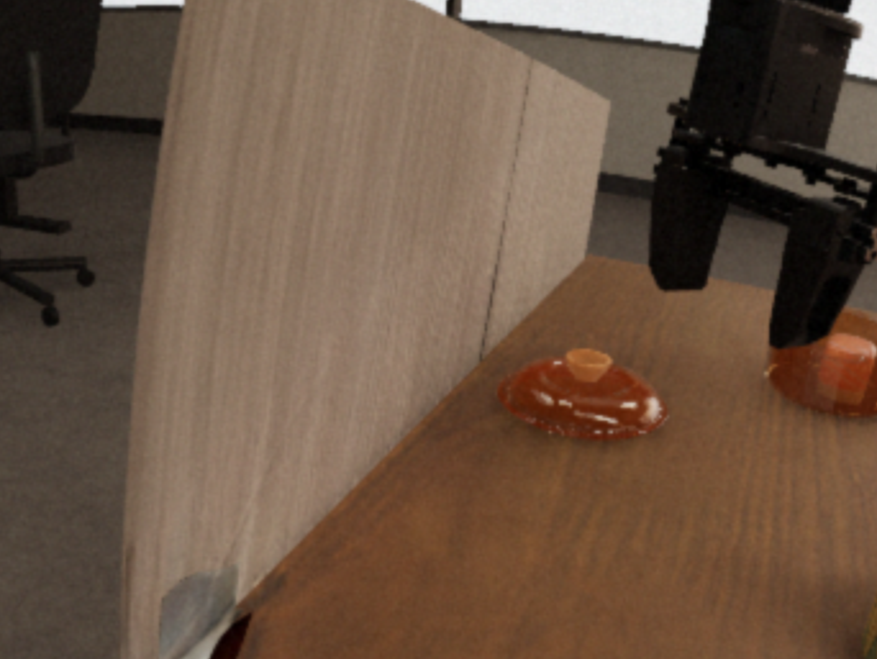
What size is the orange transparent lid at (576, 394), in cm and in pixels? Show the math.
Real span ≈ 8.1 cm
Edge pixels: (497, 394), (659, 394)
Span in the image = 659 − 497 = 162 px
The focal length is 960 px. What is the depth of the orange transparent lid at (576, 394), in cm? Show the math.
Distance from the camera = focal length × real span / span in the image = 960 × 8.1 / 162 = 48.0 cm
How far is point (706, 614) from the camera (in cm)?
33.0
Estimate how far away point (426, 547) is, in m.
0.356
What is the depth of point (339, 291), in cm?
33.9
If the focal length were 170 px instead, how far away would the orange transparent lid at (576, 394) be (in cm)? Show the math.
Distance from the camera = focal length × real span / span in the image = 170 × 8.1 / 162 = 8.5 cm
